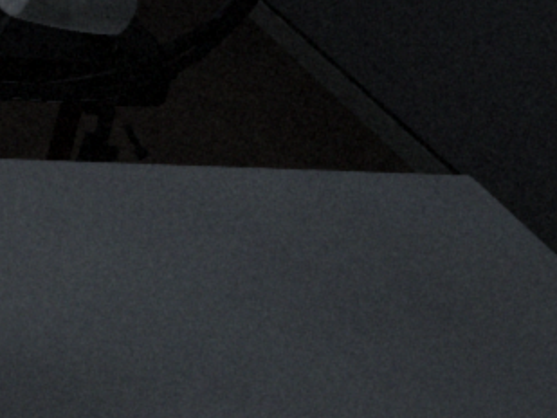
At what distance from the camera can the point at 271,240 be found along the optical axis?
115.1 cm

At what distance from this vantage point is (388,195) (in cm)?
128.0

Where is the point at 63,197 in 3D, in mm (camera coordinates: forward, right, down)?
(1123, -154, -9)

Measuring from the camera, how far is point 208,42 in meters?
0.591

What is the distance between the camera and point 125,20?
65.8 centimetres

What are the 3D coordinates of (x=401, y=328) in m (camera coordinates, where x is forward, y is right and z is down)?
(1.085, 0.084, 0.082)

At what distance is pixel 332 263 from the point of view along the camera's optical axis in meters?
1.145

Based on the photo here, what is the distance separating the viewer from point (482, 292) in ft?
3.834

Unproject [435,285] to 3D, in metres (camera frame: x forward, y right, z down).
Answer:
(1.158, 0.114, 0.056)

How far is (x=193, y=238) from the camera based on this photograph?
1121mm

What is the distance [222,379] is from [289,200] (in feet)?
0.924

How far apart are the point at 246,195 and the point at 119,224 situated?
13.3cm

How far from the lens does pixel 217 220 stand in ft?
3.793

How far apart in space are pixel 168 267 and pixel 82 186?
0.379ft

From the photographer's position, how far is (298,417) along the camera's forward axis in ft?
3.119

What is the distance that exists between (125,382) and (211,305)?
12.7cm
